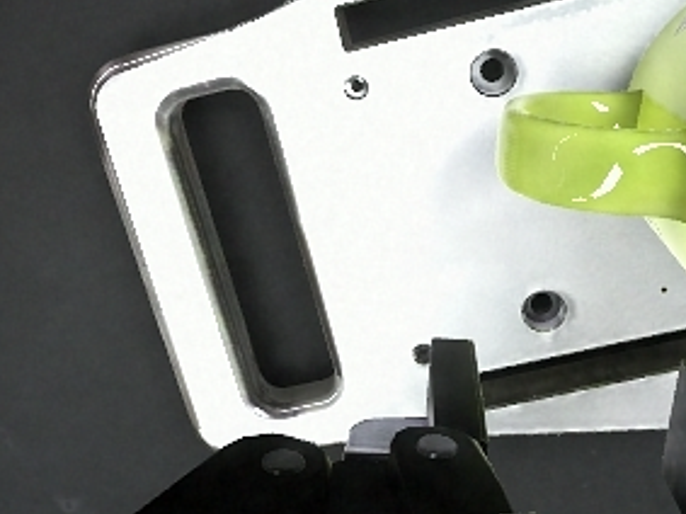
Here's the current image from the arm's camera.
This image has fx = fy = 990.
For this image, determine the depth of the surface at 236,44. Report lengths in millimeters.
271 mm.
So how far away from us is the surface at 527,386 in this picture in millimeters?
302 mm.
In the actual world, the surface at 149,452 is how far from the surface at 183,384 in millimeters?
43 mm.
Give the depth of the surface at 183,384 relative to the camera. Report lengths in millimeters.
301 mm.
